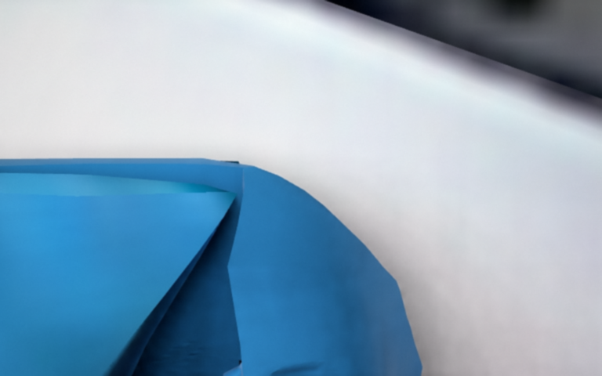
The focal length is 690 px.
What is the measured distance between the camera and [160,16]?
138 mm

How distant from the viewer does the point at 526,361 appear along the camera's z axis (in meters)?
0.134

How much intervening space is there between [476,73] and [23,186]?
8.2 centimetres

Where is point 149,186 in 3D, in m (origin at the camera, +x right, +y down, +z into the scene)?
(-0.022, 0.000, 0.102)

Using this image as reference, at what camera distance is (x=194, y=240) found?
99 mm

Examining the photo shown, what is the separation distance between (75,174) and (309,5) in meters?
0.058

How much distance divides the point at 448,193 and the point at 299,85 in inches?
1.40

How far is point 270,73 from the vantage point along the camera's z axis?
5.36 inches

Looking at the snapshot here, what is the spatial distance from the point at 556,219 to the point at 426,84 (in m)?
0.035

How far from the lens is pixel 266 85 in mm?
136

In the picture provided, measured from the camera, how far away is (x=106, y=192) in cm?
10.0

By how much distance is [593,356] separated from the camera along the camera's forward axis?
0.431ft

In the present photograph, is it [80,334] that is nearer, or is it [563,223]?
[80,334]

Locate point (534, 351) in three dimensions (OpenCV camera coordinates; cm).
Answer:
(4.5, 3.1, 13.3)

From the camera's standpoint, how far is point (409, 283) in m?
0.136

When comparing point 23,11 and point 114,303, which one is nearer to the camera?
point 114,303

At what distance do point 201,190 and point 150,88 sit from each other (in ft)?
0.148

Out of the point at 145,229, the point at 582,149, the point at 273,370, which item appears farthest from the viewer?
the point at 582,149

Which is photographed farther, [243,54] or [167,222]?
[243,54]

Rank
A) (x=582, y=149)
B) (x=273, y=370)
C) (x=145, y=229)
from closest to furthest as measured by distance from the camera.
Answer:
(x=273, y=370)
(x=145, y=229)
(x=582, y=149)

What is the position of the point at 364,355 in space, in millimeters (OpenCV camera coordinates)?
(8, 21, 86)

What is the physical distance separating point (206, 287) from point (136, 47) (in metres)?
0.055

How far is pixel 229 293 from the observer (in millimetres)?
114
